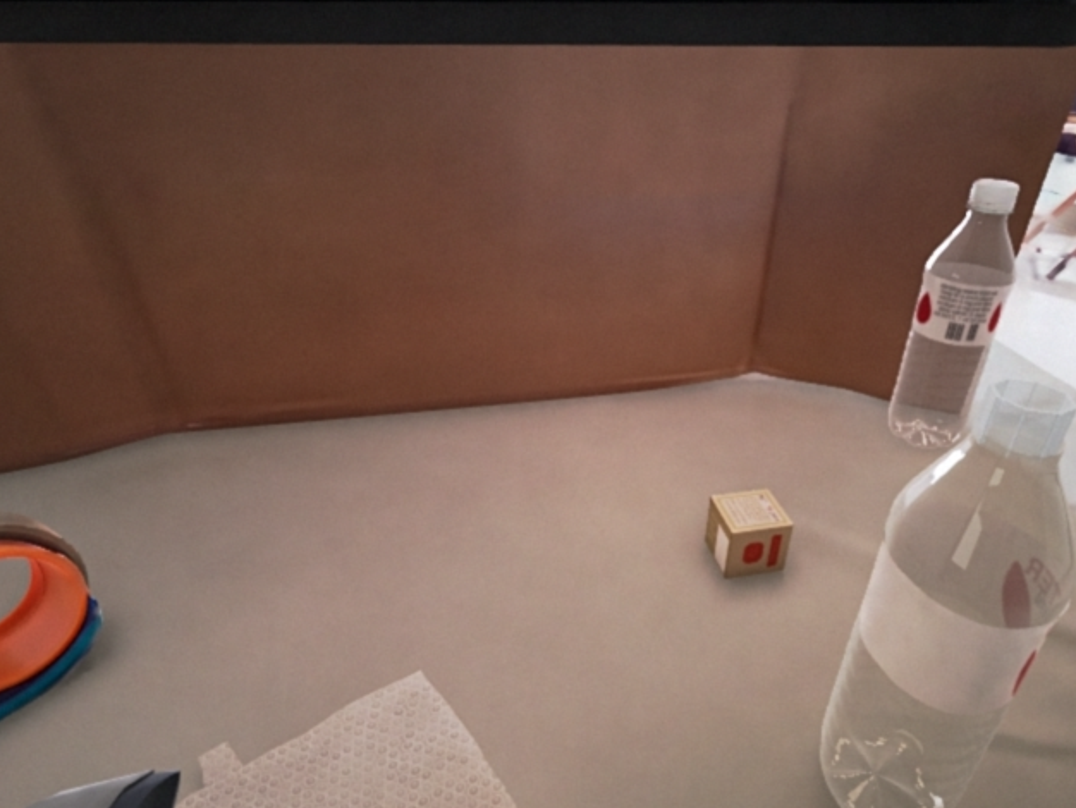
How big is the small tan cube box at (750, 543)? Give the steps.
Physical size ~ 5.8 cm
Endpoints: (744, 491), (754, 573)
Size in pixels = sqrt((754 - 744)**2 + (573 - 491)**2) = 83 px
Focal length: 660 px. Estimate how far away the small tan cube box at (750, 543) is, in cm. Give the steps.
Distance = focal length * physical size / size in pixels = 660 * 5.8 / 83 = 46.1 cm
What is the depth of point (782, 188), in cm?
61.7
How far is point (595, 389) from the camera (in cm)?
67.5
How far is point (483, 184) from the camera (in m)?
0.54
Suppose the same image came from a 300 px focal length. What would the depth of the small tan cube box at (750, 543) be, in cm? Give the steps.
Distance = focal length * physical size / size in pixels = 300 * 5.8 / 83 = 21.0 cm
